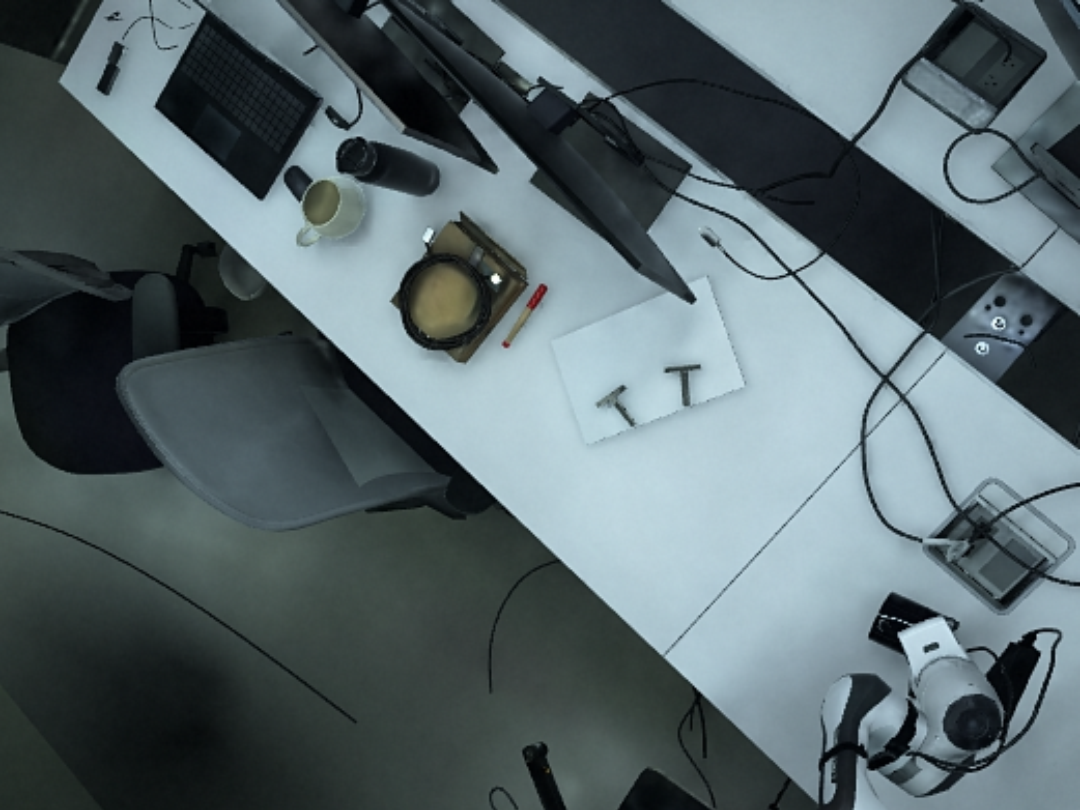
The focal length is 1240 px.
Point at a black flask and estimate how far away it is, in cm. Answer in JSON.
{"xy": [394, 164], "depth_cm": 213.1}
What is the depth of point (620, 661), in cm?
296.0
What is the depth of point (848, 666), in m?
2.012
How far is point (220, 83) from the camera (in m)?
2.467
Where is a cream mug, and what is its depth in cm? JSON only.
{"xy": [324, 212], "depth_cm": 229.8}
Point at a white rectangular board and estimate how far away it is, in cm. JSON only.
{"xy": [676, 344], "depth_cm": 209.9}
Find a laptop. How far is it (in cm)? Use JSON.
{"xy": [220, 65], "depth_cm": 246.4}
